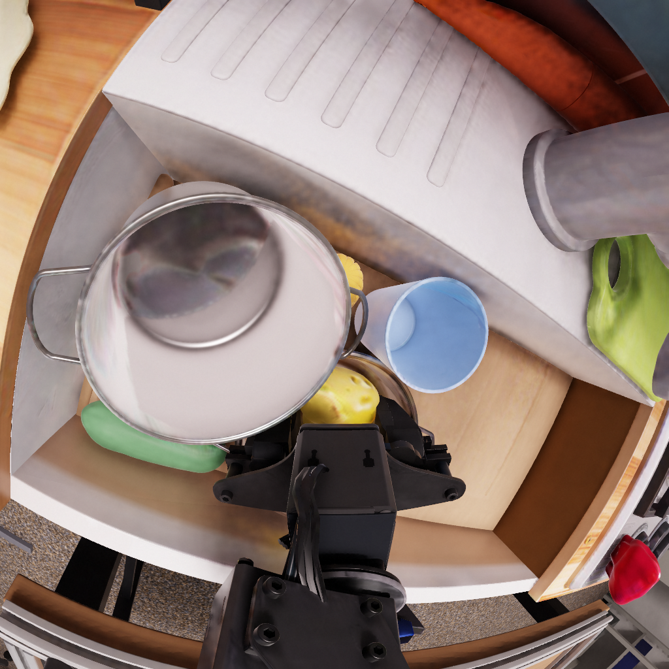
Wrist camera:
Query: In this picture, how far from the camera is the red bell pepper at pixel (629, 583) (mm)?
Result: 129 mm
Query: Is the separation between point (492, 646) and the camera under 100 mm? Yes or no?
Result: no
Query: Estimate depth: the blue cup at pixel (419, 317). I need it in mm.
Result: 191 mm
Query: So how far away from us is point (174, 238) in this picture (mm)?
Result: 140 mm
